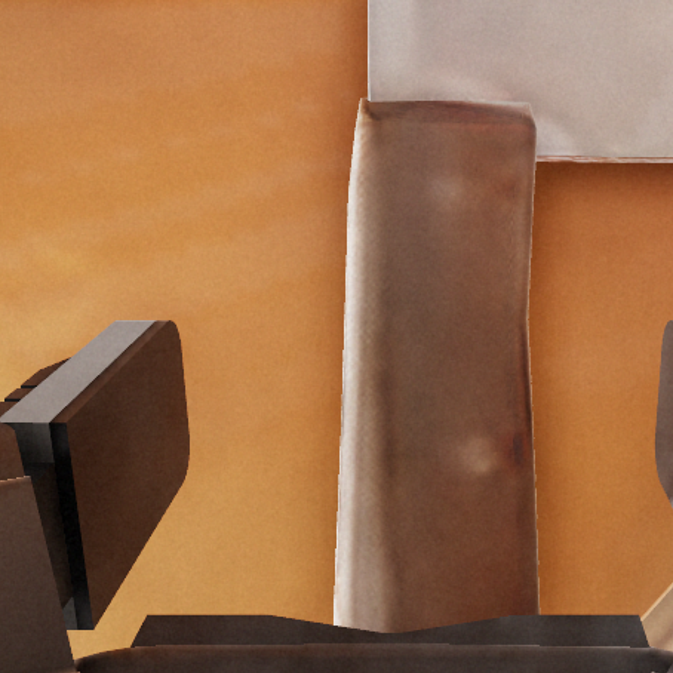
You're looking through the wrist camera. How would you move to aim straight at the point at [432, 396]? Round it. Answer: right: 0 centimetres / down: 1 centimetre
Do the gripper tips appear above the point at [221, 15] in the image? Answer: no
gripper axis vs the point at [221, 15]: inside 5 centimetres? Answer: no
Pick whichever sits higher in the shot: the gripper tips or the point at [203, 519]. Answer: the gripper tips
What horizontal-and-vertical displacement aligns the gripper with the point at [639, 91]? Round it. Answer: right: 4 centimetres / up: 3 centimetres
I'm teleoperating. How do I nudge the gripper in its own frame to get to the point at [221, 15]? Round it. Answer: left: 4 centimetres / up: 5 centimetres / forward: 9 centimetres
